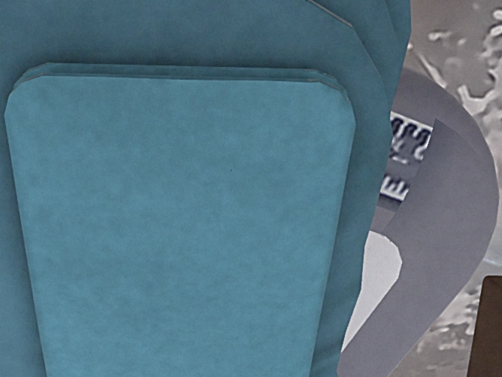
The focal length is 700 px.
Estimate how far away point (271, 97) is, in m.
0.112
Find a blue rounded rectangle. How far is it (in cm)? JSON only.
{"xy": [133, 278], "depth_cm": 13.5}
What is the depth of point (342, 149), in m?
0.117
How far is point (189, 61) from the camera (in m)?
0.118
